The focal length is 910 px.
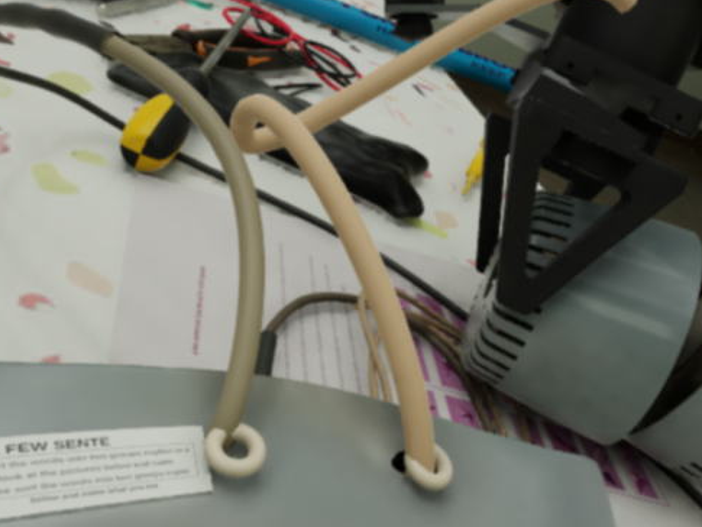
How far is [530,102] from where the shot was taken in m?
0.328

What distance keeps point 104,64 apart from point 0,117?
128 mm

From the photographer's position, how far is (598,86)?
0.377m

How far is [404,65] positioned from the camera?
9.68 inches

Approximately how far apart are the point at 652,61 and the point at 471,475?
0.215m

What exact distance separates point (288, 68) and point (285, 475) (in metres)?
0.539

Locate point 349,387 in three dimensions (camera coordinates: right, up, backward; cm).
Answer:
(0.0, -5.1, -37.4)

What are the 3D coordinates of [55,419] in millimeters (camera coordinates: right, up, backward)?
(-59, -31, -184)

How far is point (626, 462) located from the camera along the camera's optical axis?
1.341 ft

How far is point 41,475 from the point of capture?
173 mm

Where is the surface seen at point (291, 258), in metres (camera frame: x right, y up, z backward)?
(-0.029, 0.002, -0.449)

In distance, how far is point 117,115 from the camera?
0.516m

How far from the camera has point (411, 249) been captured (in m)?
0.516

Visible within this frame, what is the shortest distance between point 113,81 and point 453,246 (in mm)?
225

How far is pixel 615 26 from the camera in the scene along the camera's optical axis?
36.2 centimetres

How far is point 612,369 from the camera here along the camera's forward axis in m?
0.357
